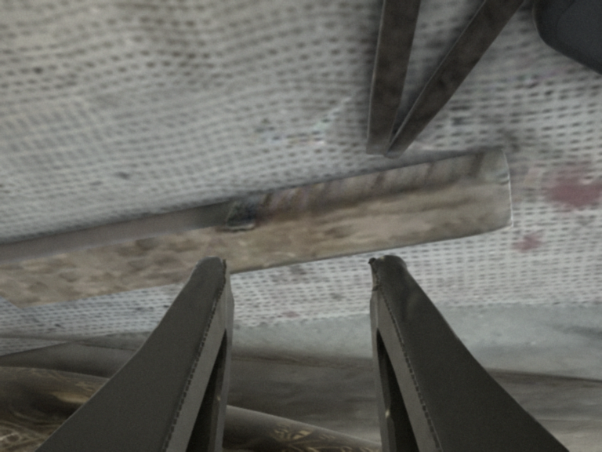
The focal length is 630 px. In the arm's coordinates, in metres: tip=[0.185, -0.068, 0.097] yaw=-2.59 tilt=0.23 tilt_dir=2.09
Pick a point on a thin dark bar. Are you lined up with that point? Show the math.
Thin dark bar: pixel (393, 54)
Going straight down, the gripper lands at: (304, 2)
Gap right in the image: about 0.024 m
Gap up in the image: about -0.008 m
Image right, in the arm's axes = (cos(yaw), sin(yaw)) = (cos(-2.59), sin(-2.59)) = (-0.852, -0.524)
Image up, in the arm's axes = (-sin(yaw), cos(yaw)) = (0.524, -0.852)
Move = gap right * image right + gap up * image up = 0.024 * (-0.852, -0.524) + (-0.008) * (0.524, -0.852) = (-0.025, -0.006) m
Goal = tip + move = (0.185, -0.068) + (-0.025, -0.006) = (0.160, -0.074) m
Distance to move = sqrt((-0.025)^2 + (-0.006)^2) = 0.026 m
Lined up (within 0.02 m)? 0.026 >= 0.02, so no
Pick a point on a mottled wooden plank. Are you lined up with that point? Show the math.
Mottled wooden plank: pixel (394, 195)
Going straight down, the gripper lands at: (304, 2)
Gap right in the image: about 0.031 m
Gap up in the image: about -0.067 m
Image right, in the arm's axes = (cos(yaw), sin(yaw)) = (cos(-2.59), sin(-2.59)) = (-0.852, -0.524)
Image up, in the arm's axes = (-sin(yaw), cos(yaw)) = (0.524, -0.852)
Move = gap right * image right + gap up * image up = 0.031 * (-0.852, -0.524) + (-0.067) * (0.524, -0.852) = (-0.062, 0.041) m
Goal = tip + move = (0.185, -0.068) + (-0.062, 0.041) = (0.123, -0.027) m
Distance to move = sqrt((-0.062)^2 + 0.041^2) = 0.074 m
Lined up (within 0.02 m)? 0.074 >= 0.02, so no
